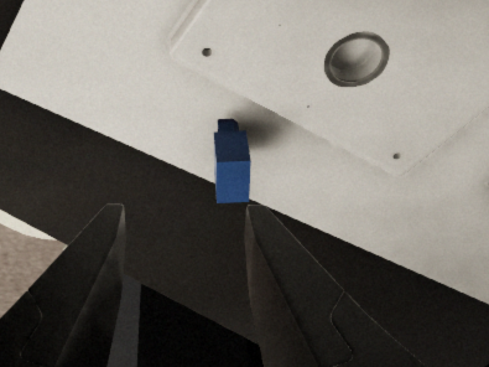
I need the approach-axis distance from the fingertips to the blue rectangular block at (229, 151).
(A) 4.2 cm (B) 6.2 cm
-> (B) 6.2 cm
left or right of the gripper, the blue rectangular block at (229, 151)?
(A) left (B) right
-> (B) right
How far off is the spot at pixel (415, 87) from the fingertips in each gripper direction?
(A) left: 8.1 cm, then up: 0.1 cm, then forward: 7.3 cm (B) right: 8.1 cm, then up: 0.1 cm, then forward: 7.3 cm
-> (B) right: 8.1 cm, then up: 0.1 cm, then forward: 7.3 cm
